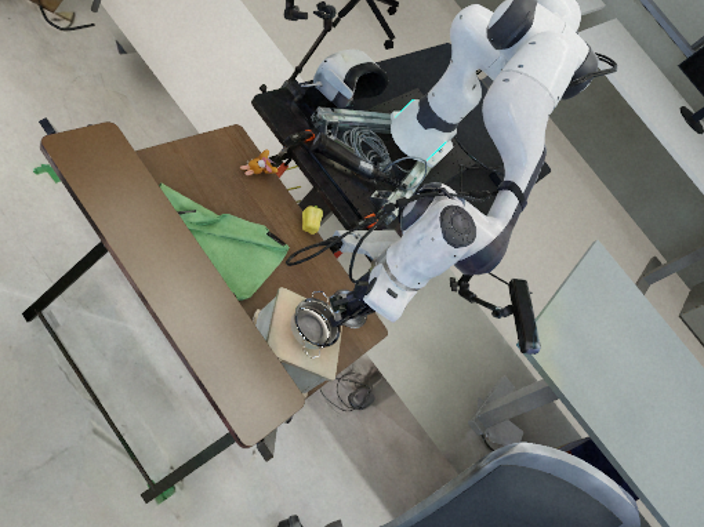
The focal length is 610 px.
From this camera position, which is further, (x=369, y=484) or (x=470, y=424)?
(x=470, y=424)

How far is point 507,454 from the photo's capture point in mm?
1096

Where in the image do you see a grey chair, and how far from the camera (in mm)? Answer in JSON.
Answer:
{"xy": [556, 505], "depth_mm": 1200}

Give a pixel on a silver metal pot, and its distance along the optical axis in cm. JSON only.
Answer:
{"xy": [316, 322], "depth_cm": 117.8}

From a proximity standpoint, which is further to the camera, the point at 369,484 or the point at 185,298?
the point at 369,484

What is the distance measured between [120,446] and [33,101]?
1.201 meters

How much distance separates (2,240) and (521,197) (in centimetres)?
148.5

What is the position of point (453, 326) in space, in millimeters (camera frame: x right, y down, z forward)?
(442, 275, 2700)

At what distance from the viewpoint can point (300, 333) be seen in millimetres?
1106

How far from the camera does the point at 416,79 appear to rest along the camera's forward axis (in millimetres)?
2003

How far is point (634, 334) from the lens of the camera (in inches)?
80.32

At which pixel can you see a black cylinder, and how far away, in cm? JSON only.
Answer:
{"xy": [373, 171], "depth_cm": 154.6}

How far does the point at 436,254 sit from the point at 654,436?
127.9cm

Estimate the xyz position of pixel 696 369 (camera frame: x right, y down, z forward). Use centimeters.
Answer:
(118.8, 36.5, 216.5)

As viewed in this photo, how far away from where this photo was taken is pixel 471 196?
1059 mm

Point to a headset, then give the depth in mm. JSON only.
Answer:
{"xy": [336, 71], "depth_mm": 1527}

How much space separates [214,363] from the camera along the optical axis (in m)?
1.006

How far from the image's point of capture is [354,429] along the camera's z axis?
2134 mm

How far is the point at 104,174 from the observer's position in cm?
106.0

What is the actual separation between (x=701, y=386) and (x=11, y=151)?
240.1 centimetres

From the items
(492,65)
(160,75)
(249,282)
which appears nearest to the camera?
(249,282)
